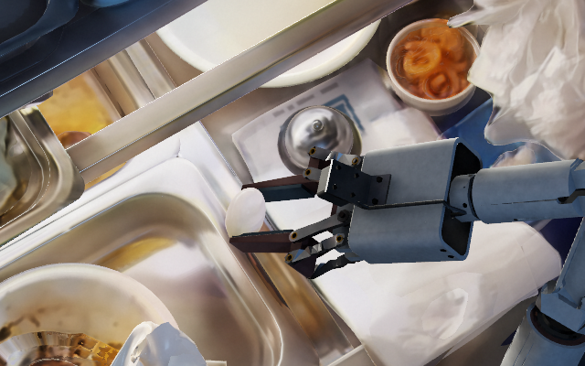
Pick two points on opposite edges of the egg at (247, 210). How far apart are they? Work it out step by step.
Physical span ≈ 3.2 cm
Endpoints: (225, 215), (265, 207)
Span in pixels = √((265 - 225)² + (215 - 207)²) = 41 px
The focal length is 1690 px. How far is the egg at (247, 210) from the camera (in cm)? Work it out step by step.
Distance = focal length · physical span / span in pixels = 1690 · 3.2 / 41 = 131.9 cm
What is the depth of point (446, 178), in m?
1.217
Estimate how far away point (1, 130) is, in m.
1.373
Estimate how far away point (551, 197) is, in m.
1.165
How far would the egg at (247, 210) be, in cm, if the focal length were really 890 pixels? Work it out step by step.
Distance = focal length · physical span / span in pixels = 890 · 3.2 / 41 = 69.5 cm
